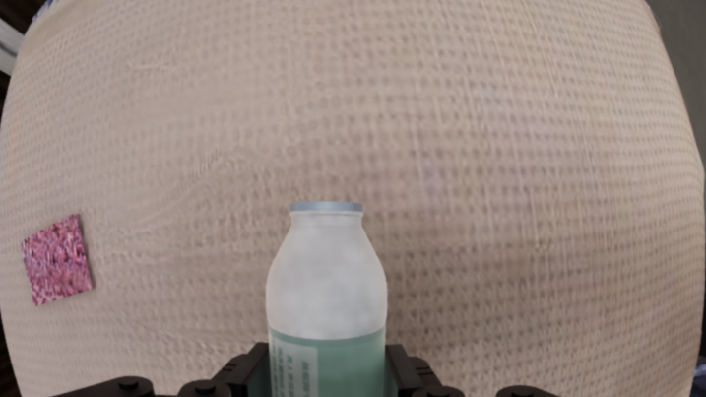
<question>fingertips to the pink patterned rectangle under 20 inches? Return a boolean.</question>
<answer>True</answer>
